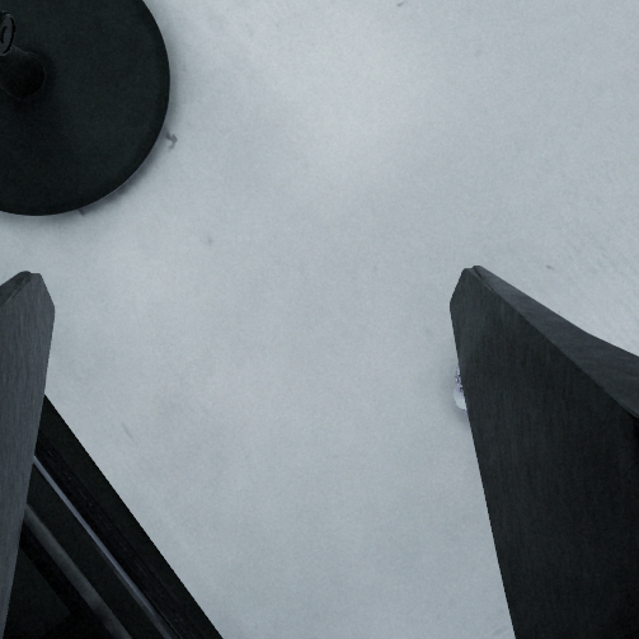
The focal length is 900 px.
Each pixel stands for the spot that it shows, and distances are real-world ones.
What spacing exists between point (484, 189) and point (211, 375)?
143 millimetres

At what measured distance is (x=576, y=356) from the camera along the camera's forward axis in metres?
0.101

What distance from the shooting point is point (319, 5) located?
376mm

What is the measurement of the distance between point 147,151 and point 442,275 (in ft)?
0.448

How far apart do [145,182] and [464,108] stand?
14.2 cm

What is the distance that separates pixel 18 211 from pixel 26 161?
0.072 feet

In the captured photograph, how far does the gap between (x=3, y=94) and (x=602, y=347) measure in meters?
0.319

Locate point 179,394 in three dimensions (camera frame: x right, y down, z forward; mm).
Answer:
(-61, 32, 393)

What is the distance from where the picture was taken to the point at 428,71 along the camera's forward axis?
1.243 ft

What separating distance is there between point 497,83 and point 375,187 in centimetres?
6.9

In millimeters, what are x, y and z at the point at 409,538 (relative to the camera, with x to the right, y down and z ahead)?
(38, 92, 399)

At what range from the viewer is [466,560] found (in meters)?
0.399

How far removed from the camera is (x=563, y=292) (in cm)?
38.8

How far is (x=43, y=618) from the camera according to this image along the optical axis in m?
0.378

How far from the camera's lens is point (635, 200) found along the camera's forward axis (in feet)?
1.258

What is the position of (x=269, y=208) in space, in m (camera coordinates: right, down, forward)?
(-0.022, -0.048, 0.385)

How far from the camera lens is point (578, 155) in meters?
0.382

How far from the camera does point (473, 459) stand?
15.55 inches

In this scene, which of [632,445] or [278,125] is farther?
[278,125]
